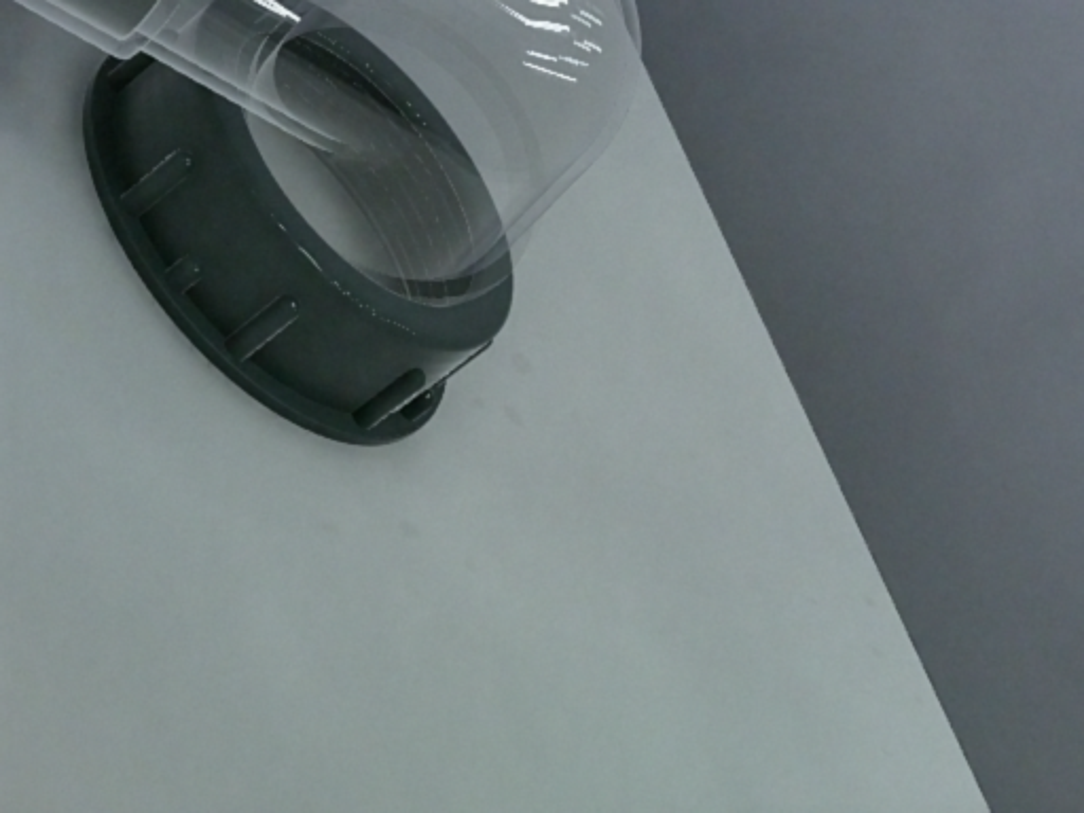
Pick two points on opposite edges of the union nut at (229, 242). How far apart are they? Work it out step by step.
Real span ~ 5.9 cm
Edge pixels: (84, 152), (448, 377)
Apparent span = sqrt((448 - 84)**2 + (377 - 152)**2) = 428 px
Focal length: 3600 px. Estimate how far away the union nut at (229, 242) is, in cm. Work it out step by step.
Distance = focal length * real span / apparent span = 3600 * 5.9 / 428 = 49.6 cm
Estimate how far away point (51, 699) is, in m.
0.421
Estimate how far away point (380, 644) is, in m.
0.481
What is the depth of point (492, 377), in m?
0.546
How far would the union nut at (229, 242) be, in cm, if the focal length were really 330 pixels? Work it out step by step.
Distance = focal length * real span / apparent span = 330 * 5.9 / 428 = 4.5 cm
